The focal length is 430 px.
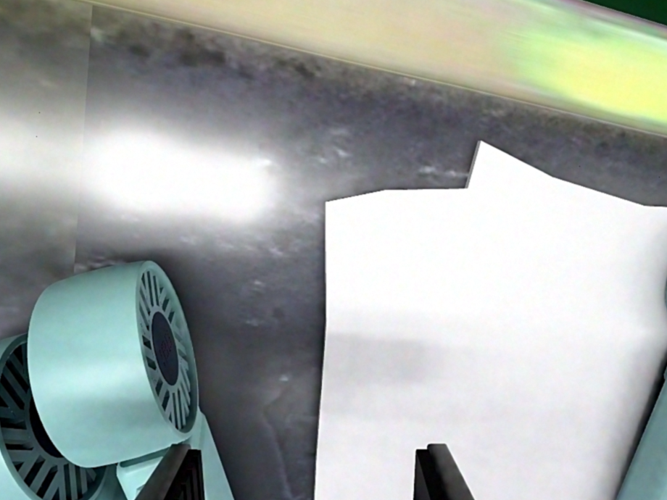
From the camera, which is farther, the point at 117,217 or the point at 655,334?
the point at 655,334

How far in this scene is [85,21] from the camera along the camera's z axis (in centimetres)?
16.3

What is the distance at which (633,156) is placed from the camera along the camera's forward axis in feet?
0.71

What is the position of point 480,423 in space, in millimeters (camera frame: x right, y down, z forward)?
(78, 92, 226)

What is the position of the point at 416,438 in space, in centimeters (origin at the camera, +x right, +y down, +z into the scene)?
(4.3, 9.8, 22.0)

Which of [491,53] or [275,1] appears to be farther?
[491,53]

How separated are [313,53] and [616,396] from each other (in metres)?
0.24

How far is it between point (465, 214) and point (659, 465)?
176mm

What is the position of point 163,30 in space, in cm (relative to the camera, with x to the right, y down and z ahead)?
(-6.6, -8.5, 16.8)

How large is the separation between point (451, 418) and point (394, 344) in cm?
5.4

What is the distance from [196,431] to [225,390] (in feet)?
0.11

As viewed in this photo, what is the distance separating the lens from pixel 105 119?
170 mm

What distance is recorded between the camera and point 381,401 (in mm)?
212

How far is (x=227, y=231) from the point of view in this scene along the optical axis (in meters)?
0.19

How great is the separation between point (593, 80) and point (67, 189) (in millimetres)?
235

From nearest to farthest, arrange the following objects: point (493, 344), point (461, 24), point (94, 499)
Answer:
point (94, 499) < point (461, 24) < point (493, 344)

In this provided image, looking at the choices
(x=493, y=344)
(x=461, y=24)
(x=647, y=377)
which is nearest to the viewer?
(x=461, y=24)

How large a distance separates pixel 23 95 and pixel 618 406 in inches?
12.82

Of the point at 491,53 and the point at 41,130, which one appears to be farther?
the point at 491,53

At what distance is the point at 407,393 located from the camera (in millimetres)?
214

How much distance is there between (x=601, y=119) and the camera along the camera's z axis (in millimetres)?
206

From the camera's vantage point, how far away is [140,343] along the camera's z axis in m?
0.12

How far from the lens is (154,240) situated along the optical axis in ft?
0.59
